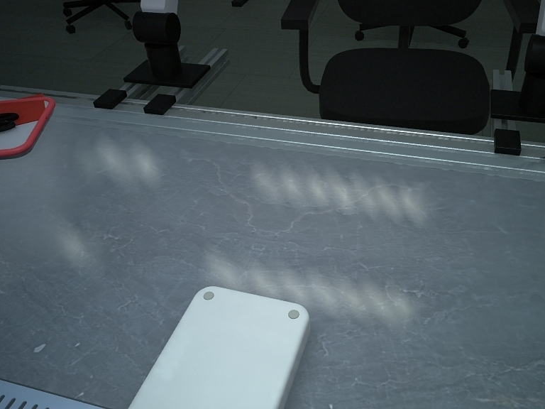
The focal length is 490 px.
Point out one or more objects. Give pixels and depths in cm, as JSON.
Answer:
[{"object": "writing board", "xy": [39, 116], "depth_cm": 76.5}]

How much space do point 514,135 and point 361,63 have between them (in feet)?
3.114

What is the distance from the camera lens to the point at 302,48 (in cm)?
143.2

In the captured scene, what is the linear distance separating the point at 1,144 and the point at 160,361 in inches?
18.48

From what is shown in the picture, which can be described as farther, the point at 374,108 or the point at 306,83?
the point at 306,83

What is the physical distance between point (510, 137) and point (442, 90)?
0.766 meters

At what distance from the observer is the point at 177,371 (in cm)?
39.6

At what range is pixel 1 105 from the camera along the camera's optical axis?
2.637 feet

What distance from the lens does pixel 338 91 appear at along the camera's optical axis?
1.391m

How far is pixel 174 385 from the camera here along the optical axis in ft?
1.268

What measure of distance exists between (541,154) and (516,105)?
0.383 feet

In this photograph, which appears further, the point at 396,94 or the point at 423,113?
the point at 396,94

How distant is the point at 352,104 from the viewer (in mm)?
1329

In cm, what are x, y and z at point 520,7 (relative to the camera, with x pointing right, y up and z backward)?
(62.7, 49.9, -121.0)

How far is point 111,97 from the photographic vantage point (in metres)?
0.810

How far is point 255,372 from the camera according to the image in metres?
0.388

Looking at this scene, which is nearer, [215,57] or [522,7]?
[215,57]

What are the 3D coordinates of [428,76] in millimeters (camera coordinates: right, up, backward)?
(457, 377, -1422)
